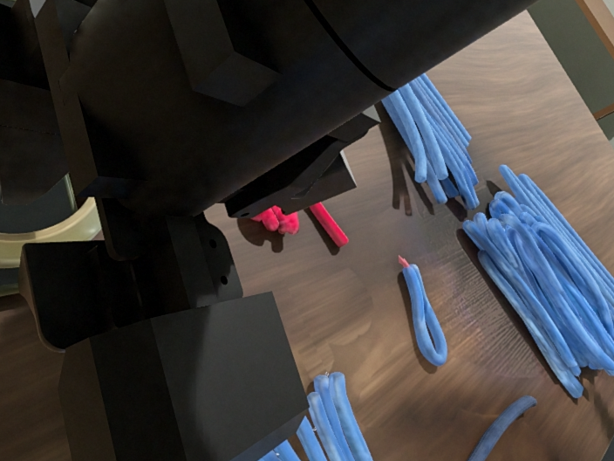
Between the spot at pixel (153,120) and the spot at pixel (604,278), the more distant from the lens is the spot at pixel (604,278).
The spot at pixel (143,369) sits 3.2 inches from the camera.
The camera sees the blue pipe cleaner seen at (322,425) at a depth of 9.2 inches.
Comparing how far the long doubled pipe cleaner seen at (517,264) and the spot at pixel (172,131) are from the camera, the farther is the long doubled pipe cleaner seen at (517,264).
From the viewpoint of this photo, the spot at pixel (252,87) is 2.8 inches away.
From the spot at pixel (172,131) to the spot at pixel (604,278) it is 22.0 inches.
